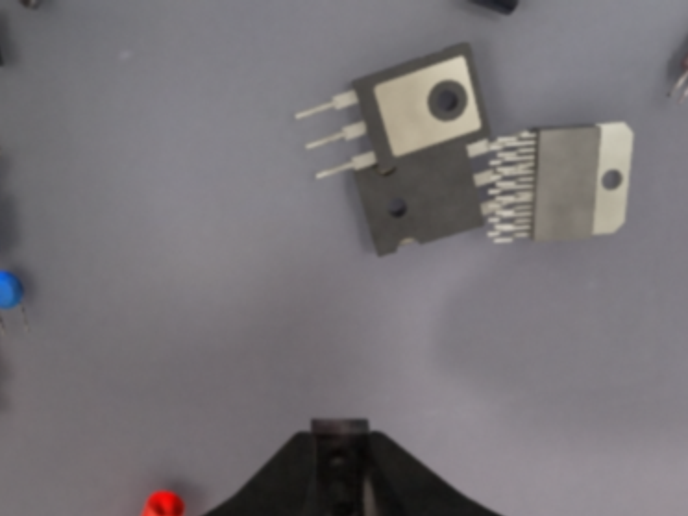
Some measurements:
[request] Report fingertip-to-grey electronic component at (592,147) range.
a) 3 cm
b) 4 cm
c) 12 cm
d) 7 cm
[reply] d)
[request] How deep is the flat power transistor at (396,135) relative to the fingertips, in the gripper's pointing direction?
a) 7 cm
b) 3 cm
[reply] b)
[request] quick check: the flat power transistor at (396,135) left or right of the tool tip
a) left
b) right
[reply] b)
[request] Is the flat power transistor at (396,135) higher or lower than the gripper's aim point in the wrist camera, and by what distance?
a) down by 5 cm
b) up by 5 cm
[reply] b)
